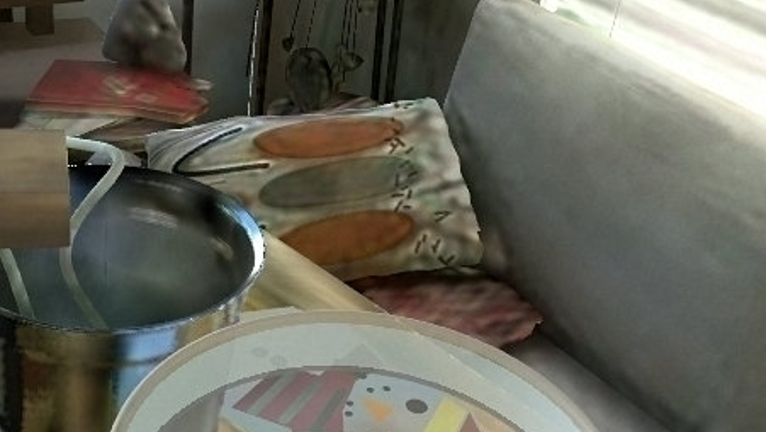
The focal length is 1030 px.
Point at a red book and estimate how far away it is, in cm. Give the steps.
Location: (78, 75)
Opposite edges: (37, 82), (205, 98)
Apparent size = √((205 - 37)² + (98 - 82)²) = 169 px
Real size ≈ 25.1 cm
Depth = focal length × real size / apparent size = 1030 × 25.1 / 169 = 153.0 cm
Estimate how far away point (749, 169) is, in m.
1.214
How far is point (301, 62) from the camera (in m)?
1.741
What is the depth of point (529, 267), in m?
1.432
